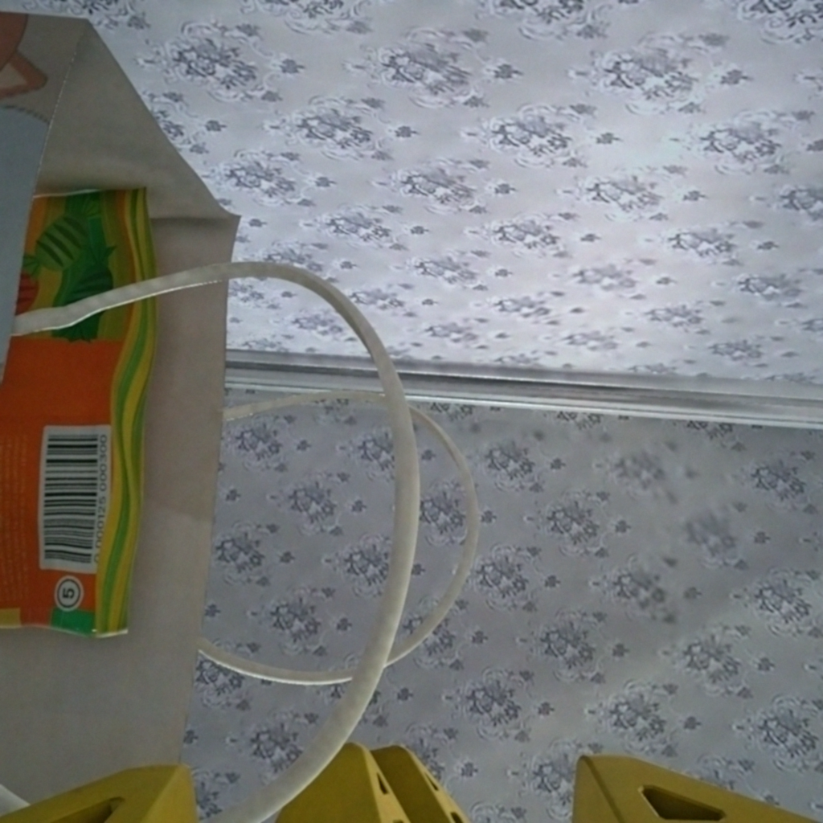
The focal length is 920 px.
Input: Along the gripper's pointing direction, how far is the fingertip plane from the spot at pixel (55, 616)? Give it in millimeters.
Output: 135 millimeters more.
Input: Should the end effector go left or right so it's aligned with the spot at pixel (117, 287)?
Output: Pretty sure it's left.
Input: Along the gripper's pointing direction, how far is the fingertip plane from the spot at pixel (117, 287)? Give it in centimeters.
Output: About 19.3 centimeters along the axis.
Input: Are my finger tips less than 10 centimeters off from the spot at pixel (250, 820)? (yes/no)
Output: yes
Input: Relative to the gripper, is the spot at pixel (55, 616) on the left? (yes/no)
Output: yes
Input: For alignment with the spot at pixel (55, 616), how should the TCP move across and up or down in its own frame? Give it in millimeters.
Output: Go 91 millimeters left and 78 millimeters down.
